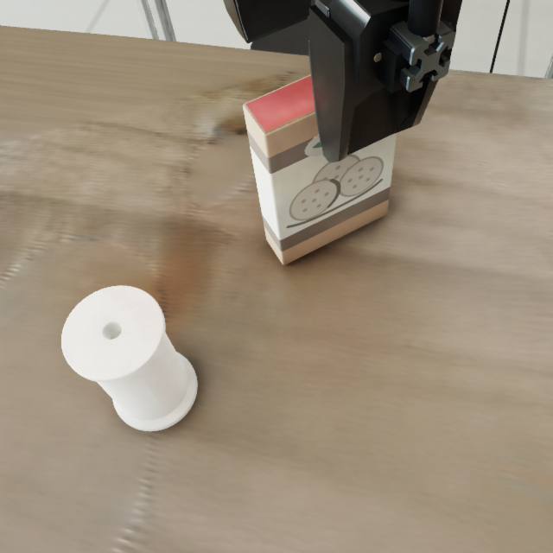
What's the range from the camera to the white spool at pixel column 139, row 355? Roughly is fine.
Answer: 17 cm
Measure the straight-line distance from the spot at column 488, row 323 to the white spool at pixel column 139, row 355. Roughly is fine.
Answer: 12 cm
Need to know if the spot at column 116, row 269 is further from the camera than the spot at column 114, row 294. (yes/no)
Answer: yes
